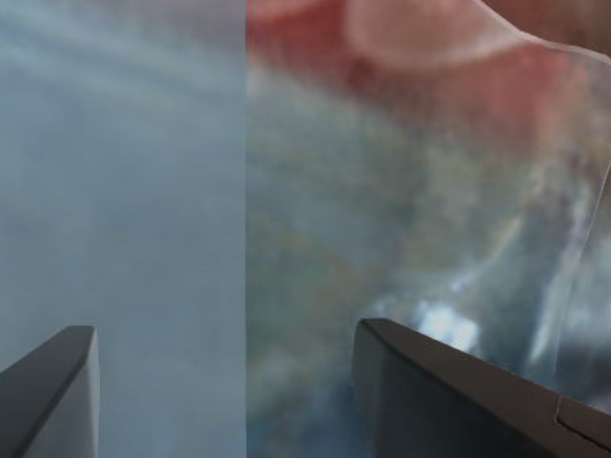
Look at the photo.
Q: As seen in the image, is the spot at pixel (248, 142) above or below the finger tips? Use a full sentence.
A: The spot at pixel (248, 142) appears above the finger tips in the image.
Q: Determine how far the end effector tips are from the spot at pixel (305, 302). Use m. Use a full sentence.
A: Right now, the spot at pixel (305, 302) is 0.022 metres from the gripper tips.
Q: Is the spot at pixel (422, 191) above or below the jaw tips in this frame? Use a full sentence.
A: In the frame, the spot at pixel (422, 191) is above the jaw tips.
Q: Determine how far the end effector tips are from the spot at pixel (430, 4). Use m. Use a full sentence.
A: Right now, the spot at pixel (430, 4) is 0.064 metres from the gripper tips.
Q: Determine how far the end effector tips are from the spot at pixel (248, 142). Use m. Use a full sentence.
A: Right now, the spot at pixel (248, 142) is 0.035 metres from the gripper tips.
